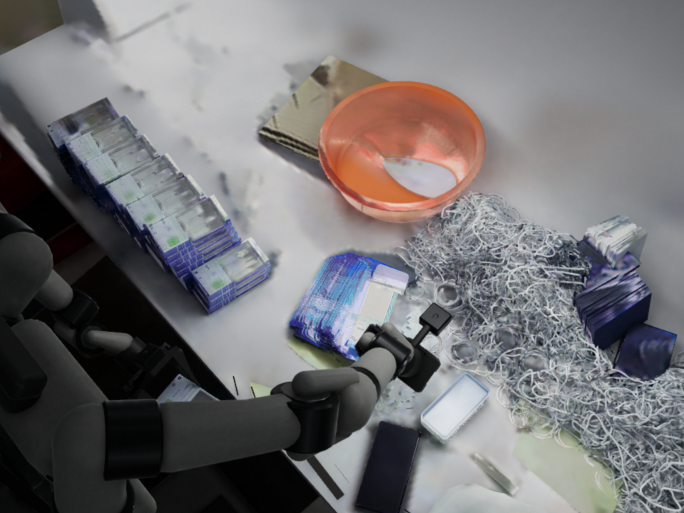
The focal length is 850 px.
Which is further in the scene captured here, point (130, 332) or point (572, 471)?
point (130, 332)

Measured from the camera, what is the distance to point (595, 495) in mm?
1481

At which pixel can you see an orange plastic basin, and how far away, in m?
(384,107), 1.914 m

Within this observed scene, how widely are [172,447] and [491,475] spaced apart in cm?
74.3

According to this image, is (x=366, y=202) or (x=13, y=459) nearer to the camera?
(x=13, y=459)

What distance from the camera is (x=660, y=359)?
1.553 metres

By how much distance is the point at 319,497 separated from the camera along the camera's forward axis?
7.234 ft

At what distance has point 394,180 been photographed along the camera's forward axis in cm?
186.1

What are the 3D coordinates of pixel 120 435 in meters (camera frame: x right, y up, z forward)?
(-0.240, -0.193, 0.925)

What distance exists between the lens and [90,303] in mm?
1508

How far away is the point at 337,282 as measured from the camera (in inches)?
67.65

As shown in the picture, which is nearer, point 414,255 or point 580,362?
point 580,362

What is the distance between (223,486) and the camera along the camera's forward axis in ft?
6.677

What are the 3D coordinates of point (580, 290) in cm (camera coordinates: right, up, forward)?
(44.6, -6.3, 159.9)

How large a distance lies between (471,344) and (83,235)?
55.92 inches

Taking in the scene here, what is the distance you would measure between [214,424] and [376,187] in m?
0.968

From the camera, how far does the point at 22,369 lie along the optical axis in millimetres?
916

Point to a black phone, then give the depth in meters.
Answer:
[398, 463], 1.522 meters
